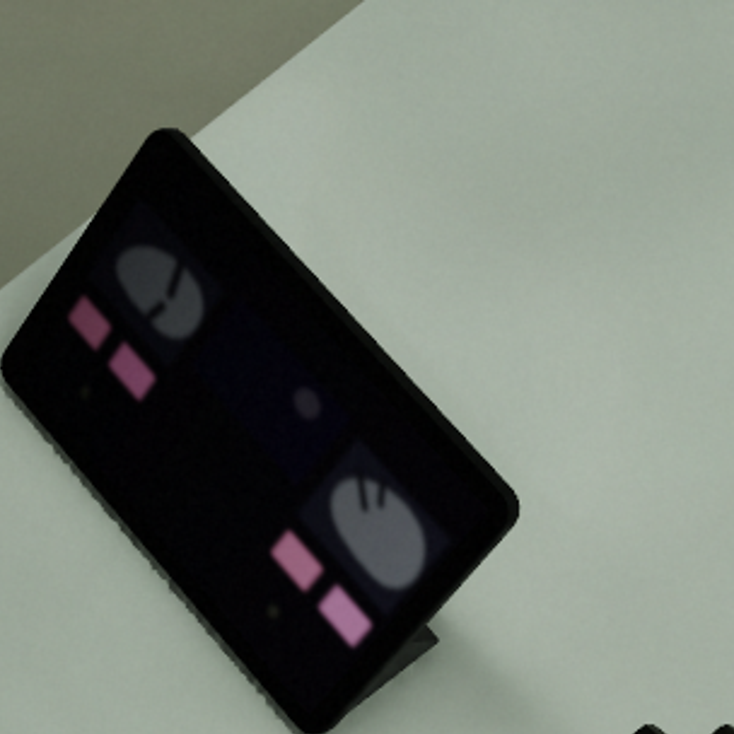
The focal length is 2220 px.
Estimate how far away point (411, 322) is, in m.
1.029
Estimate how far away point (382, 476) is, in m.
0.897
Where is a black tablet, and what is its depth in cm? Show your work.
Pixel: (339, 462)
Edges: (72, 247), (437, 642)
Size in the image = sqrt((437 - 72)^2 + (642 - 247)^2) = 538 px
True size ≈ 23.3 cm
Depth = focal length * true size / size in the image = 2220 * 23.3 / 538 = 96.1 cm
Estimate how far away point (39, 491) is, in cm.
99.3
